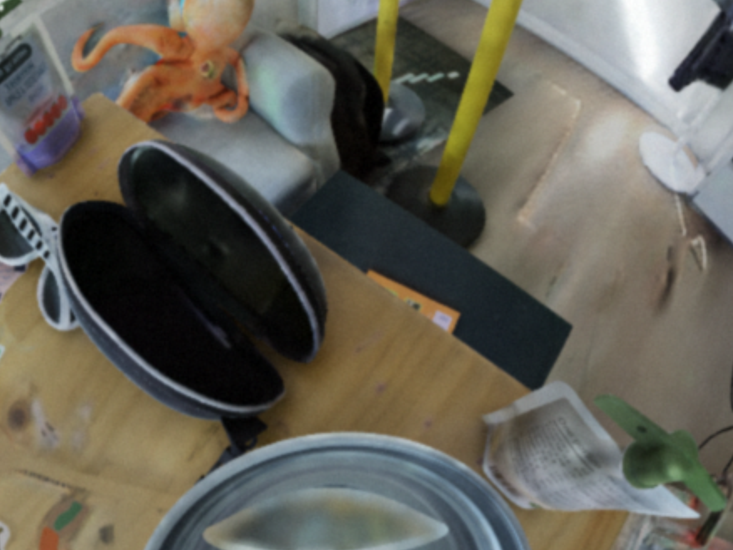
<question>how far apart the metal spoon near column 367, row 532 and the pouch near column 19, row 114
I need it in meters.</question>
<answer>It's about 0.335 meters.</answer>
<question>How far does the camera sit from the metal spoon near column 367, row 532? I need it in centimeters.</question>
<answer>The depth is 3.8 centimeters.</answer>
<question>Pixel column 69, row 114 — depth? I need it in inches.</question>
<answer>Close to 10.5 inches.</answer>
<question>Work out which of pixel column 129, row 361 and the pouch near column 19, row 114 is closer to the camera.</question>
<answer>Pixel column 129, row 361 sits closer.</answer>
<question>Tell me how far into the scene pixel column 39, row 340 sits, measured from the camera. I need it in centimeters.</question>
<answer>Around 21.5 centimeters.</answer>
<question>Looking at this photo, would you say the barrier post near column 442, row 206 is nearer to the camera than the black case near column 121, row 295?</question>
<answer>no</answer>
